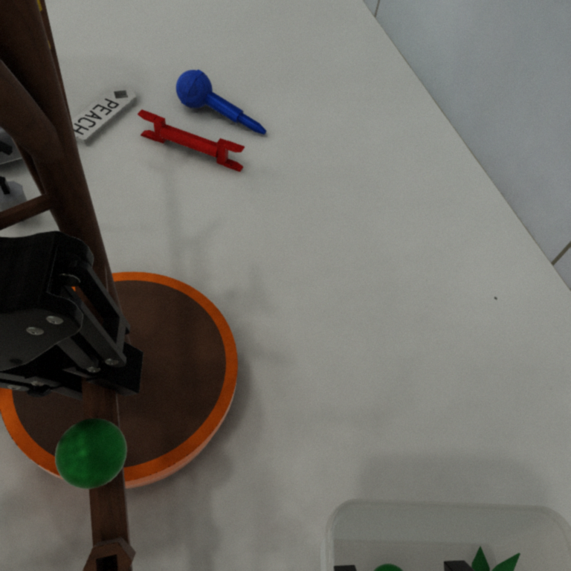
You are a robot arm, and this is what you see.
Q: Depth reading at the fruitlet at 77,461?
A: 15.3 cm
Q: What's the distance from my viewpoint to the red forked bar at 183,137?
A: 43.5 cm
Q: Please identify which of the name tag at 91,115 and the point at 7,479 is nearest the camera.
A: the point at 7,479
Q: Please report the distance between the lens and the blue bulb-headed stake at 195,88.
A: 45.9 cm
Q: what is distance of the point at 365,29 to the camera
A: 61.0 cm
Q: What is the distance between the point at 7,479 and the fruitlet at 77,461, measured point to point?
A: 16.8 cm
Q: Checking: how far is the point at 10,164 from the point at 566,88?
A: 44.7 cm
